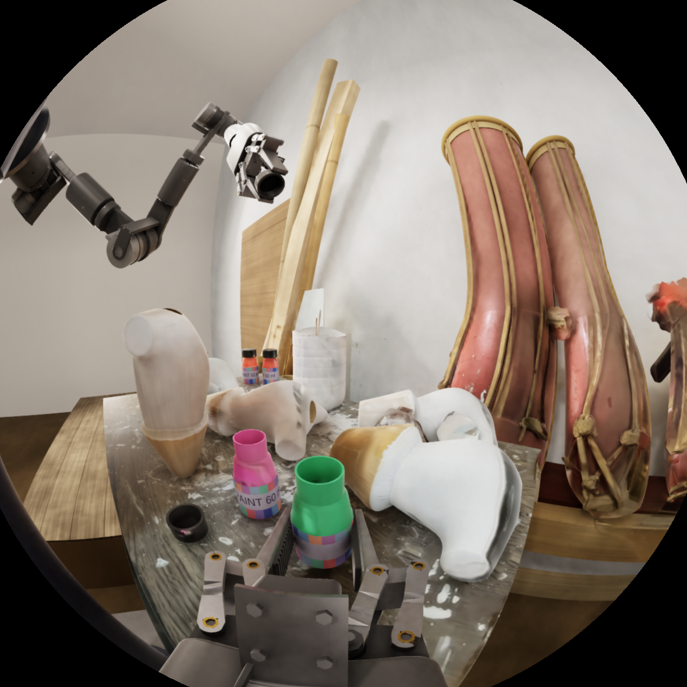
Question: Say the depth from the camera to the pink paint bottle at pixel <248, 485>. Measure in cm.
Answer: Approx. 18.2 cm

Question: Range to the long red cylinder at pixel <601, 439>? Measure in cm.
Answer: Approx. 24.7 cm

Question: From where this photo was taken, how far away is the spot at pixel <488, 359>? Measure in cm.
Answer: Approx. 40.6 cm

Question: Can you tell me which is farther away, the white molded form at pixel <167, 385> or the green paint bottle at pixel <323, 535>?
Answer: The white molded form

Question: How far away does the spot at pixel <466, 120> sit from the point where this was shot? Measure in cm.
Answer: Approx. 38.9 cm

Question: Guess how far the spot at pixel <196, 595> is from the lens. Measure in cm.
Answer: Approx. 9.7 cm

